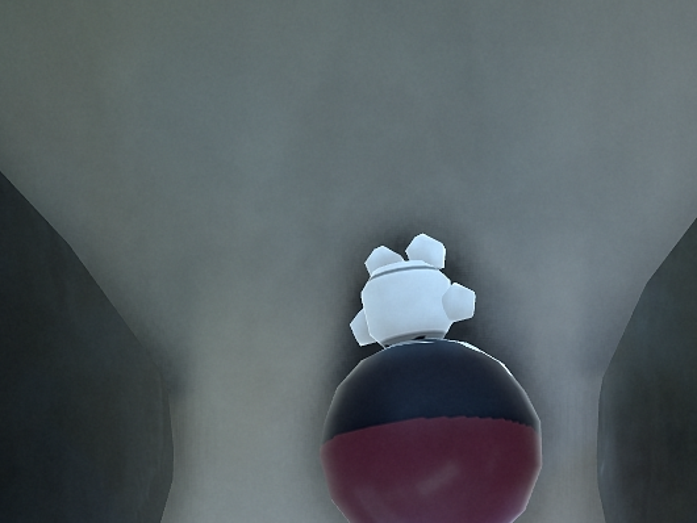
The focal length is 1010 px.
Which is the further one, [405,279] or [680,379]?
[405,279]

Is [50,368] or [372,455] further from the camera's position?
[372,455]

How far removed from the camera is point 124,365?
0.267ft

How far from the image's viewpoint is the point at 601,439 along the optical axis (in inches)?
3.58

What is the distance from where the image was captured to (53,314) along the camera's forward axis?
66 mm

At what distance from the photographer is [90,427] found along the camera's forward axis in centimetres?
7.4

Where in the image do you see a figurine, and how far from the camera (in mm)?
[417,454], 86 mm

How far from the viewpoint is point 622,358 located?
0.080 meters

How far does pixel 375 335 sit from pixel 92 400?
1.26 inches

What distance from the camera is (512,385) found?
3.63 inches

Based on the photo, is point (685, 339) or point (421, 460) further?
point (421, 460)

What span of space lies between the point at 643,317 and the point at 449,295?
0.027 m

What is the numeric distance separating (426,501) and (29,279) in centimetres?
4.0

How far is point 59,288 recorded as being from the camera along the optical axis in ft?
0.219

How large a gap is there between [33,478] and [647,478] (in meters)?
0.043

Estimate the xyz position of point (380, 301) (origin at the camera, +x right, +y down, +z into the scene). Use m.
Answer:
(0.003, 0.004, 0.096)

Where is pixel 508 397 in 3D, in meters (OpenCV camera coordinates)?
(0.014, 0.012, 0.090)

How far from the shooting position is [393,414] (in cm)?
8.8
